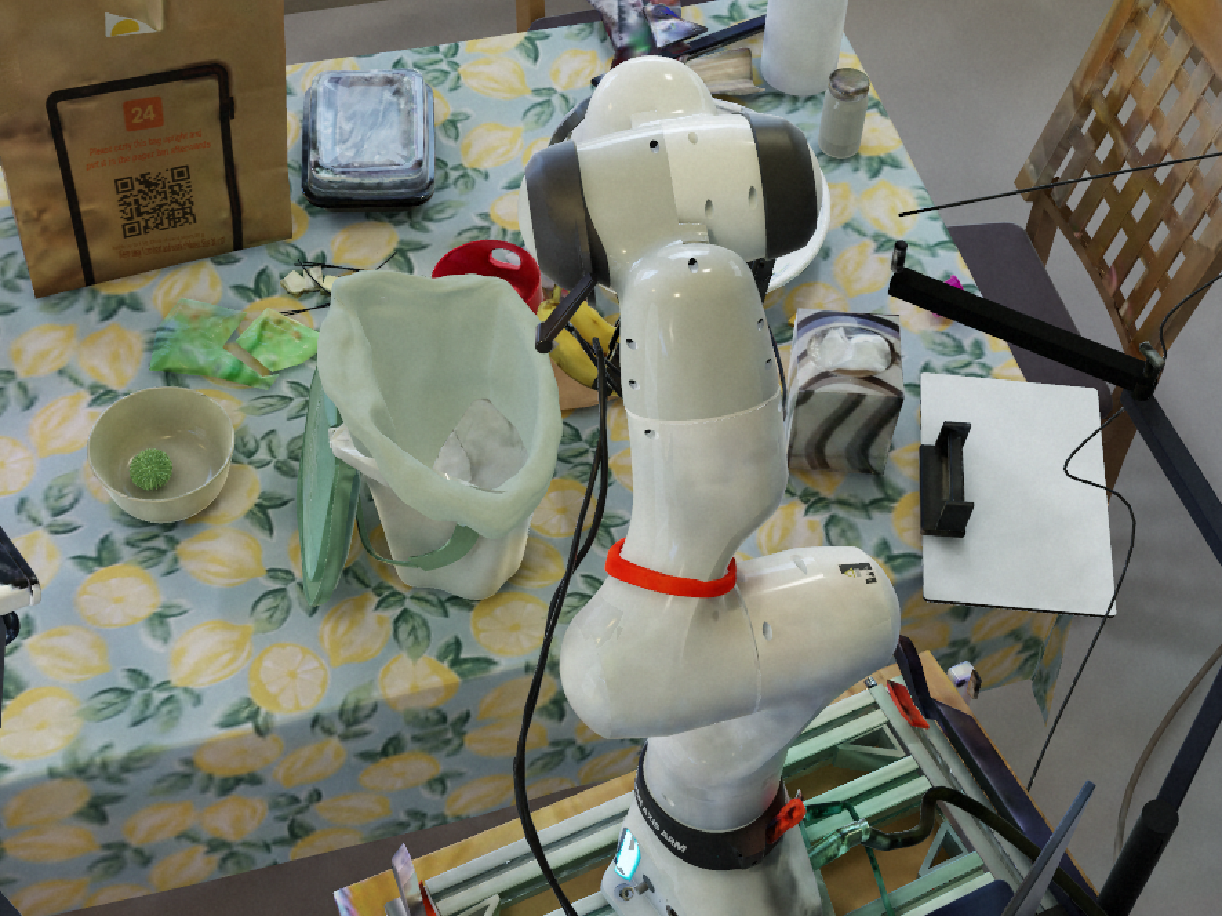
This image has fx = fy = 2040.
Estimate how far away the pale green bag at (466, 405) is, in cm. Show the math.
Physical span ≈ 21.5 cm
Edge pixels: (332, 401), (559, 408)
Apparent span = √((559 - 332)² + (408 - 401)²) = 227 px
Depth = focal length × physical span / apparent span = 2040 × 21.5 / 227 = 193.2 cm
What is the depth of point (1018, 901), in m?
1.273
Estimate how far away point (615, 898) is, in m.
1.717
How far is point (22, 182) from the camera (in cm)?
212.6
